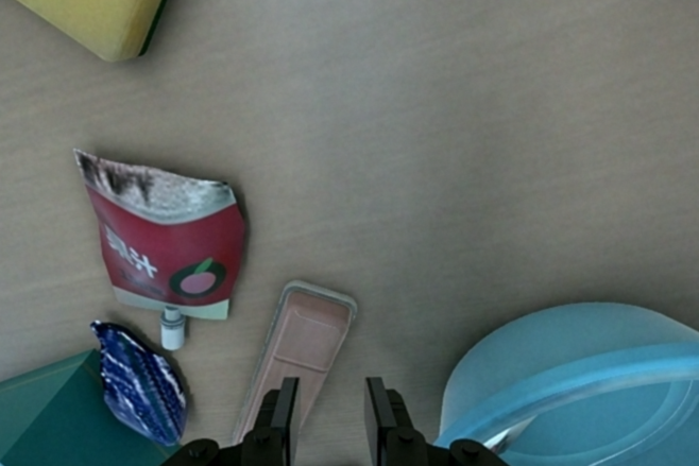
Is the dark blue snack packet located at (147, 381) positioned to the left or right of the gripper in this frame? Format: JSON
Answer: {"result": "left"}
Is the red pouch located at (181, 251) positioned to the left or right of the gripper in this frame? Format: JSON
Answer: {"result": "left"}
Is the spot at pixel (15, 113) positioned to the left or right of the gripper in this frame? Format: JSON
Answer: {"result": "left"}
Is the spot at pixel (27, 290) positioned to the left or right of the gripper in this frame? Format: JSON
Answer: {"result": "left"}
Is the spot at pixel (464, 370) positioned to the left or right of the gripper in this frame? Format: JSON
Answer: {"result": "right"}
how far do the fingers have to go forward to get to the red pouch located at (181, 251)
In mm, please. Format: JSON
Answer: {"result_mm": 67}
